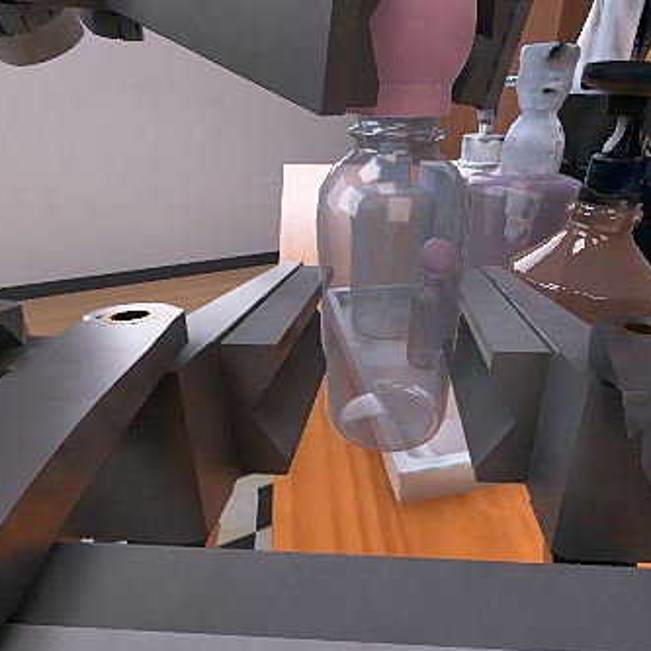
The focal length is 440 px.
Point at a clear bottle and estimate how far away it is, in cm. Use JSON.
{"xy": [401, 212], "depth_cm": 7.6}
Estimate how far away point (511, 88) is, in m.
1.56
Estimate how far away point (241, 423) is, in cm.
6.3
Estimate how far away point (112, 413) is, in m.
0.03
